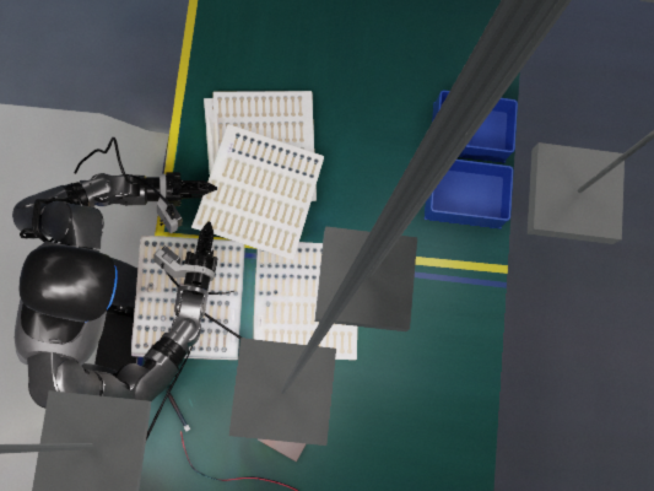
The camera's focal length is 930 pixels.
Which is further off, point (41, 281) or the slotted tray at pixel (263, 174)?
The farther one is the slotted tray at pixel (263, 174).
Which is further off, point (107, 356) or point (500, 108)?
The farther one is point (107, 356).
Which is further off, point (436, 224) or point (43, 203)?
The farther one is point (436, 224).
